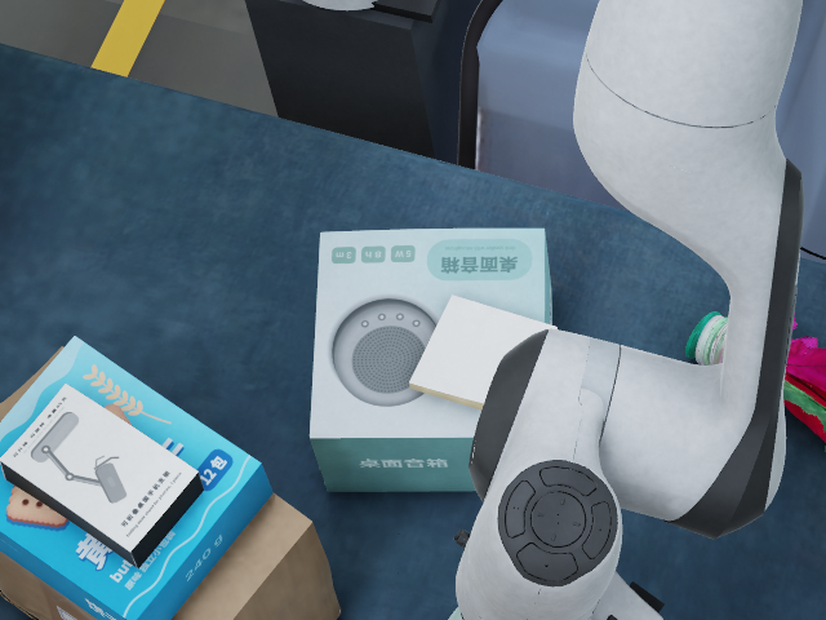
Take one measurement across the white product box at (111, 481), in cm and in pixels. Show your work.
Actual size ≈ 11.4 cm
Edge pixels: (29, 426), (175, 524)
Size in pixels = √((175 - 29)² + (524 - 426)²) = 176 px
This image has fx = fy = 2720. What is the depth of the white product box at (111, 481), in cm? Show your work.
Distance = focal length · actual size / size in pixels = 2720 · 11.4 / 176 = 176.2 cm
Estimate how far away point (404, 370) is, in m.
1.875
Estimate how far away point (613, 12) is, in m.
1.449
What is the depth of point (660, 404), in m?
1.611
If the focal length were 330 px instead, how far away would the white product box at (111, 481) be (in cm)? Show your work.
Distance = focal length · actual size / size in pixels = 330 · 11.4 / 176 = 21.4 cm
